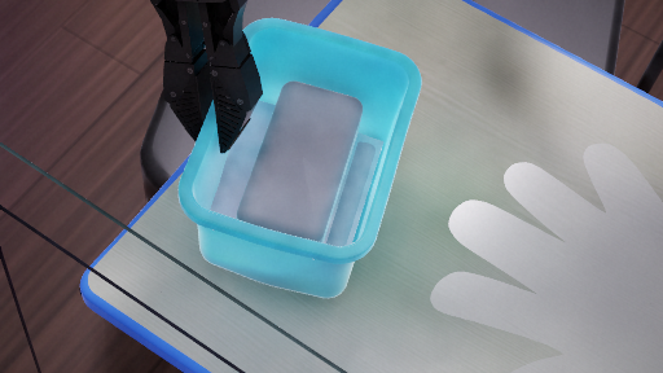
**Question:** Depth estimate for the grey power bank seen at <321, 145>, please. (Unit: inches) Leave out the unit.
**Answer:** 38.0

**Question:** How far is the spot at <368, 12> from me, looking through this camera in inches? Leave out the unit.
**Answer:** 45.5

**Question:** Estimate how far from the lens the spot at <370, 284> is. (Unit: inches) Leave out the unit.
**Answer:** 39.5

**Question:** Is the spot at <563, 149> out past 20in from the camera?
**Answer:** Yes.

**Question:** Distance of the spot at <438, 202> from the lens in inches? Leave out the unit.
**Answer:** 41.3

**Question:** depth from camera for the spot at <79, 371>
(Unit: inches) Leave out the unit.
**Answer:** 67.5

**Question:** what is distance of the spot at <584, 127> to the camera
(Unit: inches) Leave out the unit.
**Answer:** 43.2

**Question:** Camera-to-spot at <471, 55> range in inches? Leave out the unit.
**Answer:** 44.7

